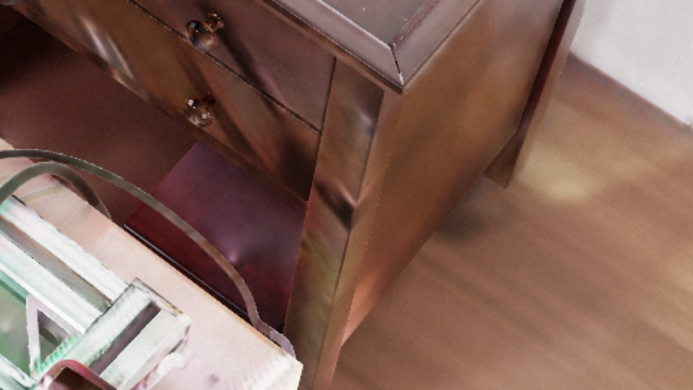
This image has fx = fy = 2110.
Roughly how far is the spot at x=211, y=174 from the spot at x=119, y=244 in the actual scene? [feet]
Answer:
2.2 feet
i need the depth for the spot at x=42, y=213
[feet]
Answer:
3.9 feet or so.
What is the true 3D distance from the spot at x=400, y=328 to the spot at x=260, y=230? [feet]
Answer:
That's roughly 0.7 feet.
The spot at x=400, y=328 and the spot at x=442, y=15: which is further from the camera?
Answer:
The spot at x=400, y=328 sits farther back.
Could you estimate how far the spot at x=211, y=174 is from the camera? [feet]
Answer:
Maybe 6.0 feet.
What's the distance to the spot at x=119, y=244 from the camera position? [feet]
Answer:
I'd say 3.9 feet.
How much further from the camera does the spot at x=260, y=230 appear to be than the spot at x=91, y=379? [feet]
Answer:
About 2.4 feet.
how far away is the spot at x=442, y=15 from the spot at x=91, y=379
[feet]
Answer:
Straight line: 1.2 feet.
